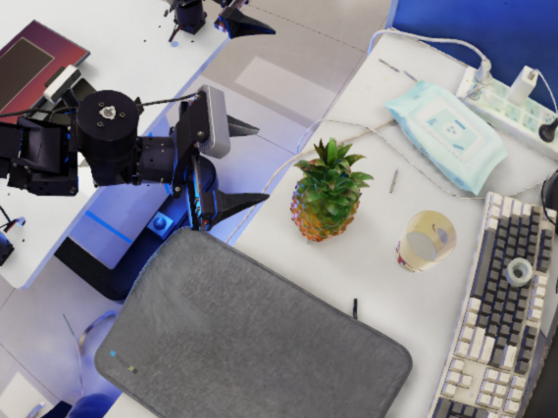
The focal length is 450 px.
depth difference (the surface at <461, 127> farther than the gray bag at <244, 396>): 141 millimetres
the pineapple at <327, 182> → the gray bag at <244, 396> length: 330 millimetres
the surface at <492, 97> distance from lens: 792 millimetres
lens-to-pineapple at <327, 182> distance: 551 millimetres
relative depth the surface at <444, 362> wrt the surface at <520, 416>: 180 millimetres
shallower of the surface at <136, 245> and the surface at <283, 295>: The surface at <283, 295>
